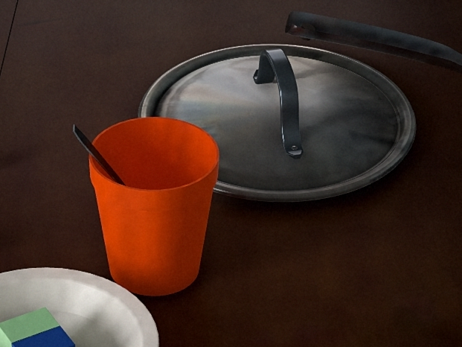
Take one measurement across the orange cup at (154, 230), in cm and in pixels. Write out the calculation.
Real size ≈ 11.1 cm
Edge pixels: (154, 117), (154, 296)
Apparent size = 296 − 117 = 179 px
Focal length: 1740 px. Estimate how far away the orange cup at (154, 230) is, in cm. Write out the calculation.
Distance from the camera = focal length × real size ÷ apparent size = 1740 × 11.1 ÷ 179 = 107.9 cm
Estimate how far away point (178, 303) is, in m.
1.076
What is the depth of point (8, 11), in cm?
136.1
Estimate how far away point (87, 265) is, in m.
1.106
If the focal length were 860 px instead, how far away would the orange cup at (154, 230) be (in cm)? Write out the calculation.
Distance from the camera = focal length × real size ÷ apparent size = 860 × 11.1 ÷ 179 = 53.3 cm
